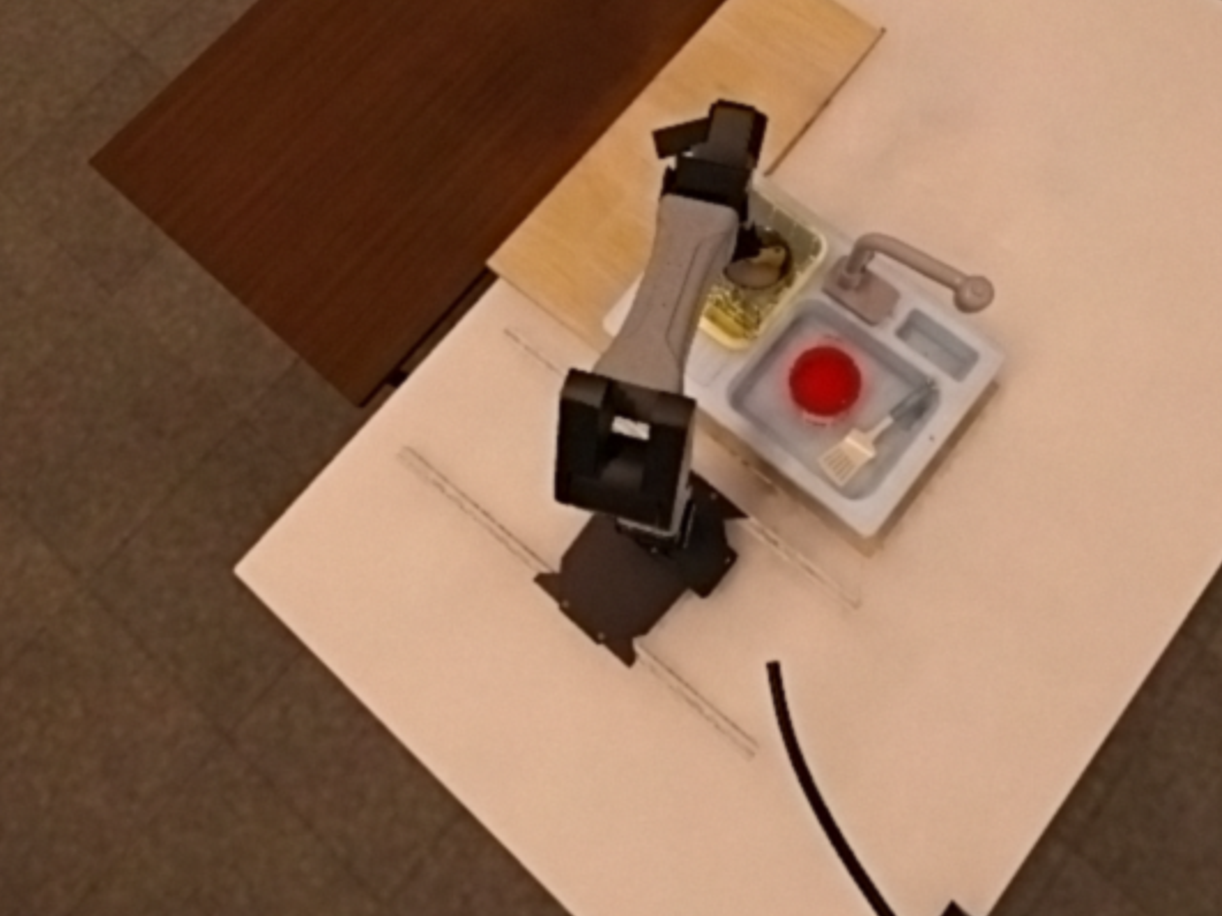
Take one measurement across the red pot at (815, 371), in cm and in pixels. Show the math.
Physical size: about 9.4 cm
Opposite edges: (798, 355), (849, 407)
Apparent size = sqrt((849 - 798)^2 + (407 - 355)^2) = 73 px
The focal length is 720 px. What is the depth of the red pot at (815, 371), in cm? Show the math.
Distance = focal length * physical size / apparent size = 720 * 9.4 / 73 = 92.7 cm
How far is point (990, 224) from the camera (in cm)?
99.6
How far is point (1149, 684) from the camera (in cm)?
152.5
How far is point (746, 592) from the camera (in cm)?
90.2
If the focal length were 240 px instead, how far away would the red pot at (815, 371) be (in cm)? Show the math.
Distance = focal length * physical size / apparent size = 240 * 9.4 / 73 = 30.9 cm
